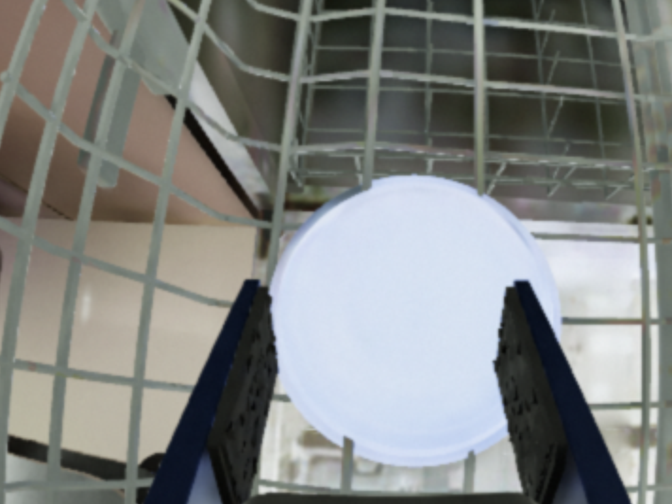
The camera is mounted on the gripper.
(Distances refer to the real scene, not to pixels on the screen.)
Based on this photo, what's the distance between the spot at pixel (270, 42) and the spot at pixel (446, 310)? ~15.4 inches
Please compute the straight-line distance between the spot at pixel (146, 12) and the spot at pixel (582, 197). ~20.4 inches
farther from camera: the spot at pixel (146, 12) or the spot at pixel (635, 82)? The spot at pixel (635, 82)
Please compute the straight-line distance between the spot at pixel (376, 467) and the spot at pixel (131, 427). ~15.2 inches
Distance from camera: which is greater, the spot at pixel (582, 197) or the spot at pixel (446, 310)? The spot at pixel (582, 197)
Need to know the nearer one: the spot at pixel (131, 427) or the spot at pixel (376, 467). The spot at pixel (131, 427)
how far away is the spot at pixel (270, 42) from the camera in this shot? ~20.1 inches
